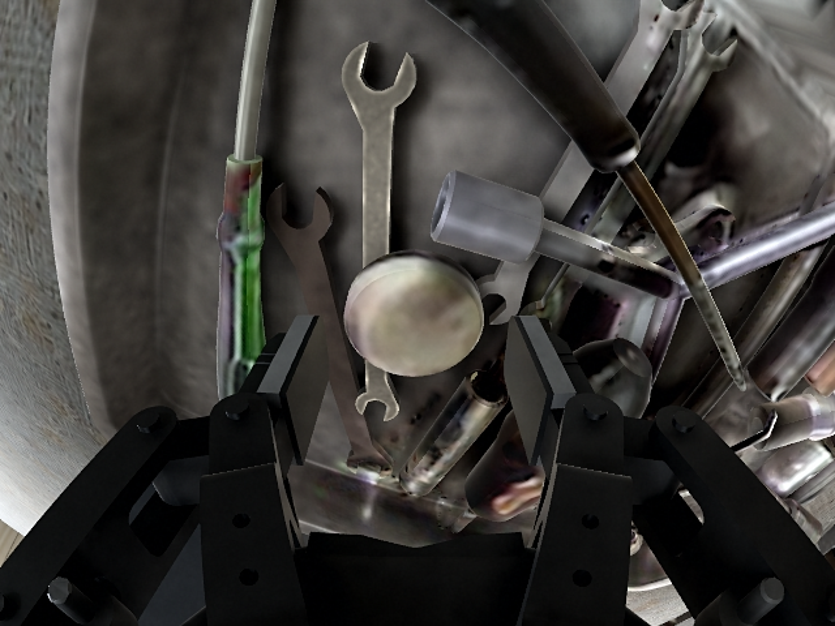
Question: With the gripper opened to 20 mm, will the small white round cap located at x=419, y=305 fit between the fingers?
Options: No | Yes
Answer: No

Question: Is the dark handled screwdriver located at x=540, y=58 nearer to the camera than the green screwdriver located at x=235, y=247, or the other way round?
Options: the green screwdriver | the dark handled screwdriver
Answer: the dark handled screwdriver

